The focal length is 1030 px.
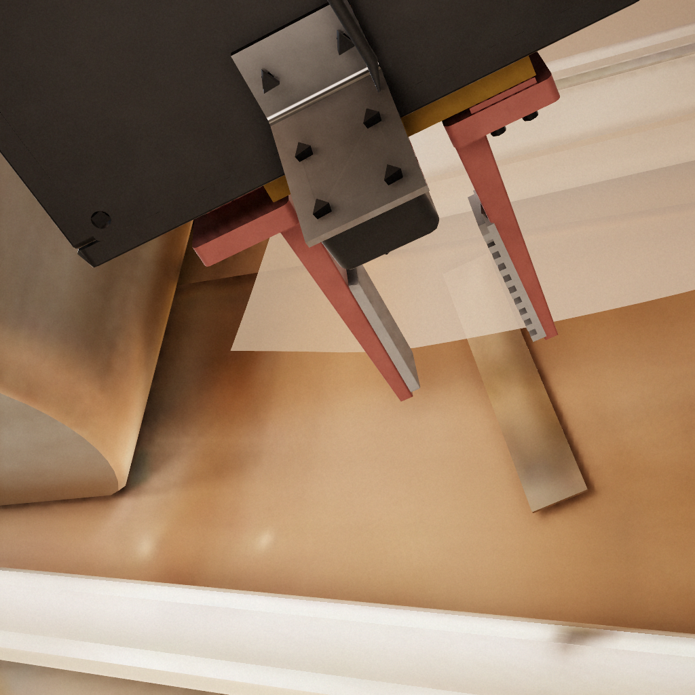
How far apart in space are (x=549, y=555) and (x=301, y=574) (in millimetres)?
83

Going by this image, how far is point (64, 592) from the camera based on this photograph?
1.069 ft

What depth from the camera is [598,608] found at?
0.962 feet

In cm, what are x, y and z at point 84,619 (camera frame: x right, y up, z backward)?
(-8.1, -8.3, -31.7)

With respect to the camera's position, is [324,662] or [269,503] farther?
[269,503]

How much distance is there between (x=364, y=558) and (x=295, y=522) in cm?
3.1

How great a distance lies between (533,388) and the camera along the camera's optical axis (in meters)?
0.338

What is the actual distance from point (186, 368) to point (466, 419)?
126 millimetres

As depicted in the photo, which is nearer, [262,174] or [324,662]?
[262,174]

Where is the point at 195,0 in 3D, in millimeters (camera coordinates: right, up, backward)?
(-31, 71, -212)

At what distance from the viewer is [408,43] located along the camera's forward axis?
22.1 centimetres

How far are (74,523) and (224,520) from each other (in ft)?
0.220

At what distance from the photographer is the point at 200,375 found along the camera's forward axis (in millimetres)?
409

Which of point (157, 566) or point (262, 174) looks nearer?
point (262, 174)

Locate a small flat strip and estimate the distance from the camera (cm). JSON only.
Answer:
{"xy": [536, 446], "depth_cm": 32.6}

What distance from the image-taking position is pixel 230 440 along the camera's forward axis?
384 mm

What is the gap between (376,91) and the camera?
219mm

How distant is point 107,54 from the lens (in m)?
0.217
